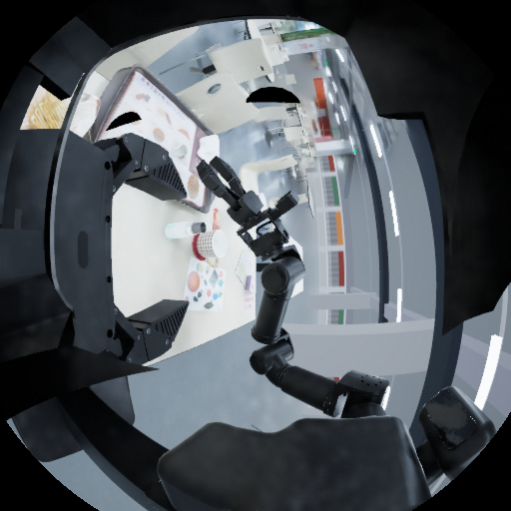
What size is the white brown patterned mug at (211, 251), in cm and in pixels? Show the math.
Actual size ≈ 10.5 cm
Opposite edges: (211, 230), (211, 267)
Apparent size = 267 − 230 = 37 px
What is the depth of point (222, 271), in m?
0.701
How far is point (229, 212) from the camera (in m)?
0.475
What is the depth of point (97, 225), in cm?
6.2
